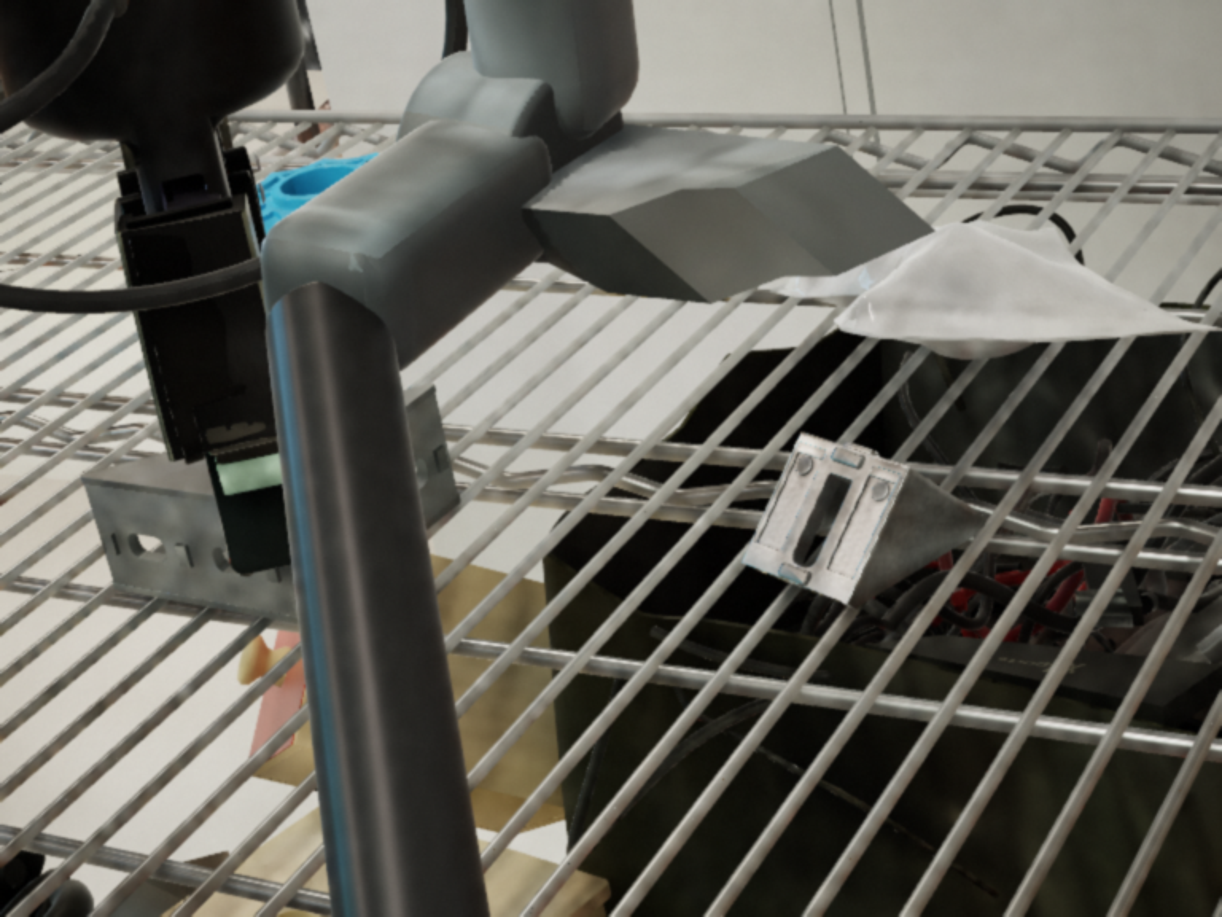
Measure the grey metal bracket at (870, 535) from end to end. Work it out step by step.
Real span ~ 4.5 cm
Edge pixels: (775, 491), (930, 563)
Span in the image = sqrt((930 - 775)**2 + (563 - 491)**2) = 171 px
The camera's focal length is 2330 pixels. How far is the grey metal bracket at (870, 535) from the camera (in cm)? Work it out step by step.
Depth = focal length * real span / span in the image = 2330 * 4.5 / 171 = 61.3 cm
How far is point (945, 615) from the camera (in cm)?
74.1
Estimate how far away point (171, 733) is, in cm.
196.6
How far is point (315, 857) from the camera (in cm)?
53.9
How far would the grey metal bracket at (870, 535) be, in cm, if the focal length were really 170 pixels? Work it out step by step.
Depth = focal length * real span / span in the image = 170 * 4.5 / 171 = 4.5 cm
